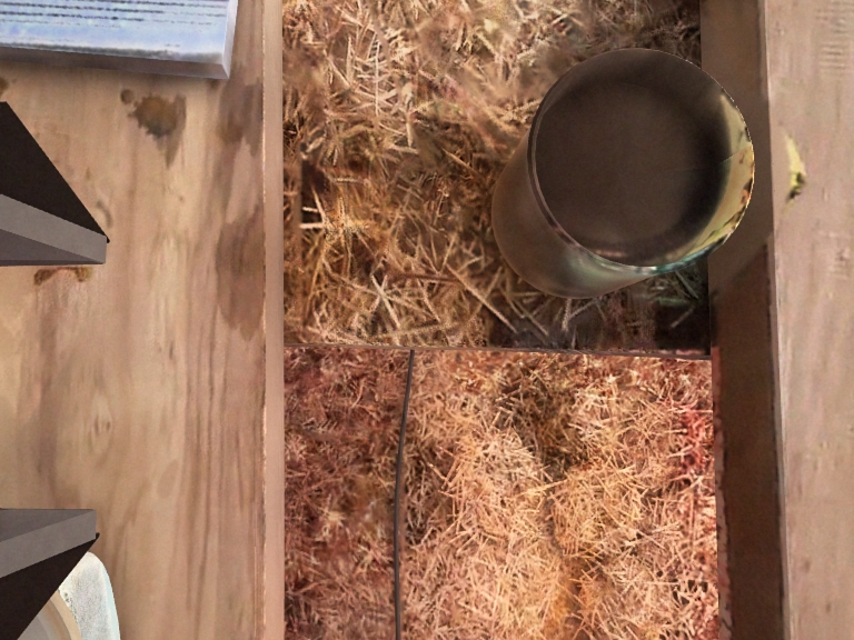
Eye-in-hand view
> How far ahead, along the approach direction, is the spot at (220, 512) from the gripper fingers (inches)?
Around 5.4 inches.
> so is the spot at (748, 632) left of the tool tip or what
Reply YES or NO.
NO.
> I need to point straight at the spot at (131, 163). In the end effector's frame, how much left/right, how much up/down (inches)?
2.0 inches to the left, 3.7 inches up.
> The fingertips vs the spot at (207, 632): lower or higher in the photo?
Higher.
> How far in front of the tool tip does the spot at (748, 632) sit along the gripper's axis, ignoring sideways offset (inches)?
Around 7.6 inches.
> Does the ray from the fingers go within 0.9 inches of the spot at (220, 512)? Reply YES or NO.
NO.
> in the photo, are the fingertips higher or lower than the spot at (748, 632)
Higher.
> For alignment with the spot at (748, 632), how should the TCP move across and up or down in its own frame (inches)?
8.7 inches to the right, 4.5 inches down.
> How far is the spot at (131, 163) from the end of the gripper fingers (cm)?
Around 16.9 centimetres.
